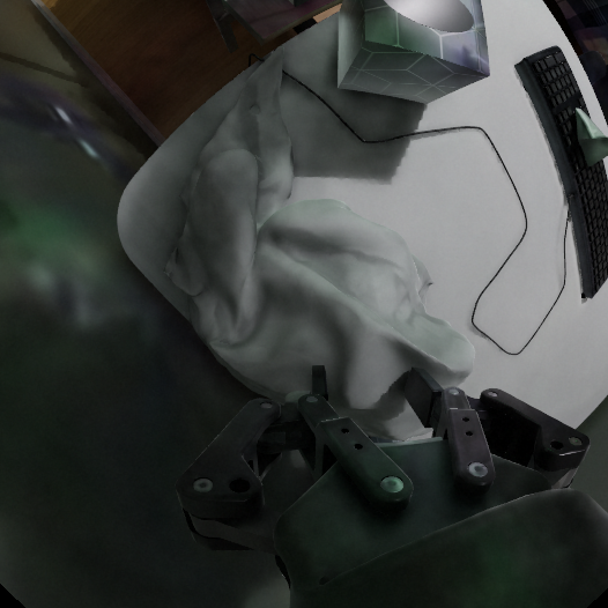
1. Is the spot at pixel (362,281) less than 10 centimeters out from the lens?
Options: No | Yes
No
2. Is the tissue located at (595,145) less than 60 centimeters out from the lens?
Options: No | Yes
Yes
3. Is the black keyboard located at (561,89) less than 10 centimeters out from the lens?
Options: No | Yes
No
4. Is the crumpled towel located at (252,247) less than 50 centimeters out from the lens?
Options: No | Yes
Yes
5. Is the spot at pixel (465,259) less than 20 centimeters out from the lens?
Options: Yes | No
No
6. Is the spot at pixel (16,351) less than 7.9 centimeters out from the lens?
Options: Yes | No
No
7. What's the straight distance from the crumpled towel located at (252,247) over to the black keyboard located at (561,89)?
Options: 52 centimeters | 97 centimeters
52 centimeters
